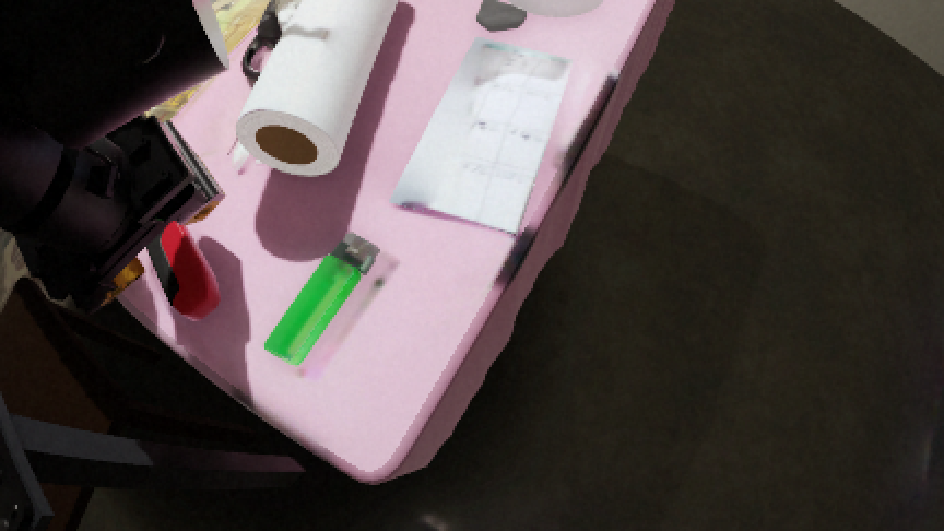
ok so the green lighter and the flat dark grey polygon, which one is further away from the camera in this shot The flat dark grey polygon
